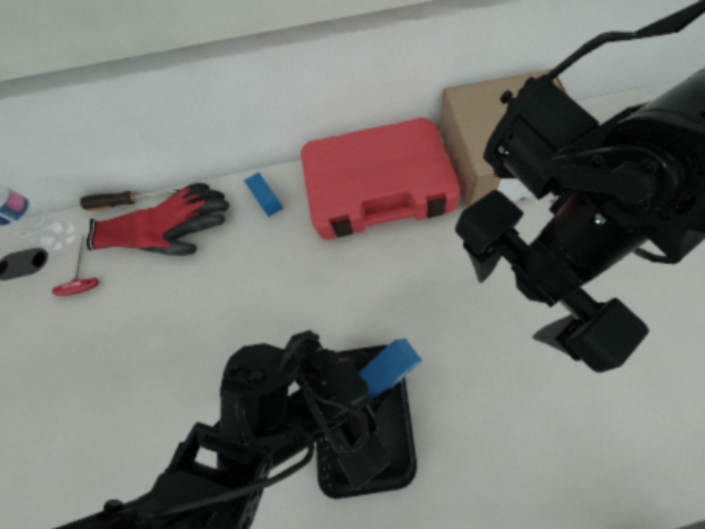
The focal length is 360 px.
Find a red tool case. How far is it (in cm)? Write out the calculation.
Position in the image: (394, 155)
Edges: (306, 193), (450, 162)
Span in the image = sqrt((450 - 306)^2 + (193 - 162)^2) = 147 px
Real span ≈ 28.2 cm
Depth = focal length * real span / span in the image = 360 * 28.2 / 147 = 69.1 cm
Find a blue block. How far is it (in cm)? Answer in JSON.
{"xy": [389, 371], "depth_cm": 47.0}
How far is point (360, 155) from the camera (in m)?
0.704
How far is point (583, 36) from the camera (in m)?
0.696
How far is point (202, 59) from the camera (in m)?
0.560
